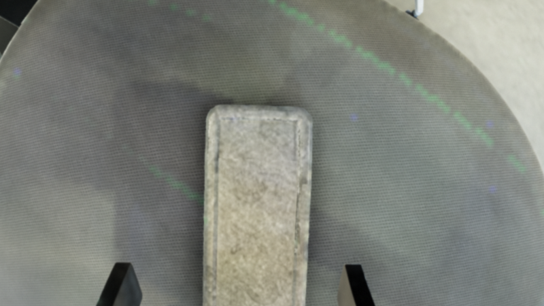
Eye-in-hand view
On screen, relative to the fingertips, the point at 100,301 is lower.
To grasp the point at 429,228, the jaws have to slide right.
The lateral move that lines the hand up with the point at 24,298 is 16 centimetres to the left.
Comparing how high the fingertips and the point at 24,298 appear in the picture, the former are higher.
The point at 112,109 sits 12 centimetres from the gripper's fingertips.
